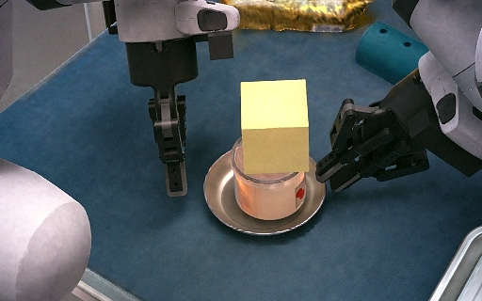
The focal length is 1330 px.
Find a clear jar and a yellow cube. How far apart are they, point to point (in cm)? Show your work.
Clear jar: pixel (251, 200), depth ≈ 143.6 cm
Yellow cube: pixel (276, 134), depth ≈ 137.1 cm
Difference across the image ≈ 7.5 cm
Depth difference = 143.6 − 137.1 = 6.5 cm
Straight-line distance = √(difference across the image² + depth difference²) = √(7.5² + 6.5²) = 9.9 cm
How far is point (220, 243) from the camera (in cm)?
144.2
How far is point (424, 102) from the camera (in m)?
1.349
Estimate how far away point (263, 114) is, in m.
1.377
